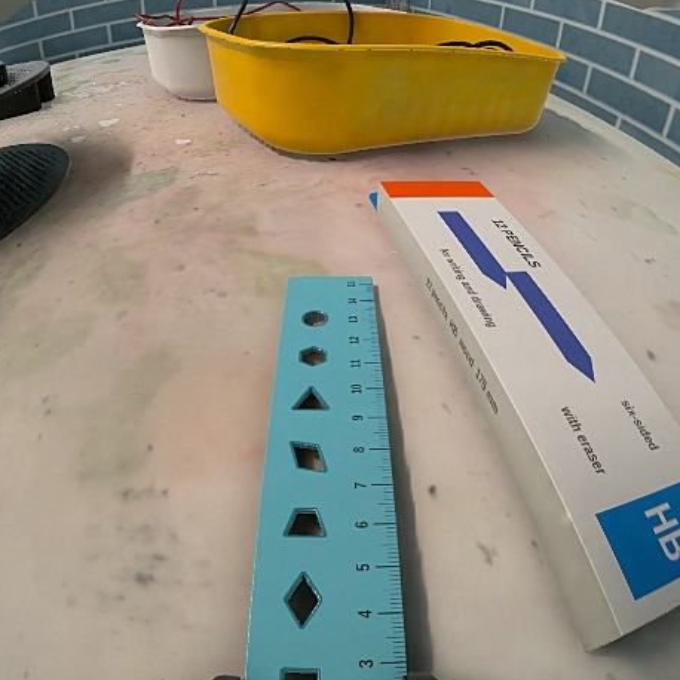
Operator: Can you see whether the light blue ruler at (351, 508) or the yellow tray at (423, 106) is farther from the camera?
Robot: yellow tray
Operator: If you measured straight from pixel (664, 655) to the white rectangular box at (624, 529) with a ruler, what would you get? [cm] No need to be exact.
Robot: 4
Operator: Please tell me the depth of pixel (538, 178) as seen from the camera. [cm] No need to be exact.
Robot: 26
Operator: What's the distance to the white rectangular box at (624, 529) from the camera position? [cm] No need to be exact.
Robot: 9
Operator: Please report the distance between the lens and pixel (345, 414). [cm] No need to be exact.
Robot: 12
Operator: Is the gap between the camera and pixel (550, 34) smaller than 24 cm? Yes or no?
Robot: no
